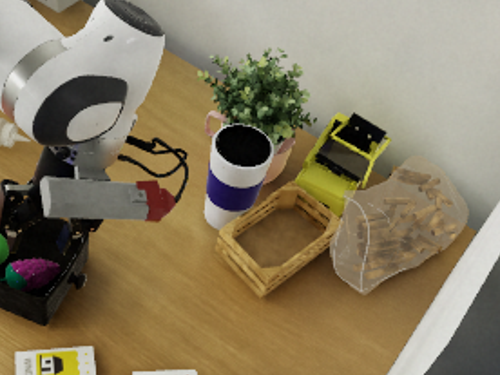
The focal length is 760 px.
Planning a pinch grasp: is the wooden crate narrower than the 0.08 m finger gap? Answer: No
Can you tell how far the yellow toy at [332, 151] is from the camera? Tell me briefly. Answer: Somewhere near 1.24 m.
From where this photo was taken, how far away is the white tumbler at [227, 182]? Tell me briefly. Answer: 1.11 m from the camera.
